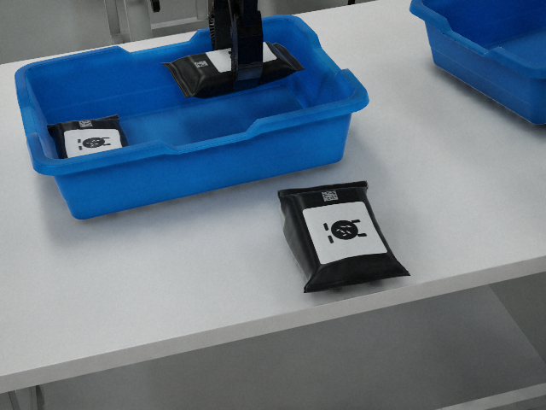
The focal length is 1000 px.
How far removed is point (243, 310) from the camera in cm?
81.2

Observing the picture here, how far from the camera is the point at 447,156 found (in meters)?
0.990

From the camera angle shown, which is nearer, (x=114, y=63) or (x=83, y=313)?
(x=83, y=313)

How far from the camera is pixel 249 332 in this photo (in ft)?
2.646

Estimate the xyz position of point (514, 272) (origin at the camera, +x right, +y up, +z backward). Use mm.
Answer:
(204, -57, -844)

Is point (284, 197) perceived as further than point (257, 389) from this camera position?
No

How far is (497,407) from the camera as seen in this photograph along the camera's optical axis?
5.290ft

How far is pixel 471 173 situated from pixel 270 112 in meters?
0.245

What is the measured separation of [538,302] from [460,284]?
1177 millimetres

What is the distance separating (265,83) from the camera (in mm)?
1039

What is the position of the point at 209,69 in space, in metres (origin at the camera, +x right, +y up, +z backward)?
(-0.065, 0.139, -1.028)

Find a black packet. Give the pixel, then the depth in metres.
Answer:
(214,74), 1.020 metres

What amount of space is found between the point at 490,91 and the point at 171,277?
0.427m

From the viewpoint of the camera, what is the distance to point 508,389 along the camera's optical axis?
5.764 ft

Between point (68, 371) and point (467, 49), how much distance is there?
0.555m

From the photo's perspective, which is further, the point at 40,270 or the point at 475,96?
the point at 475,96

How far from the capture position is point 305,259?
2.699ft

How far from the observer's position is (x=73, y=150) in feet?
3.243
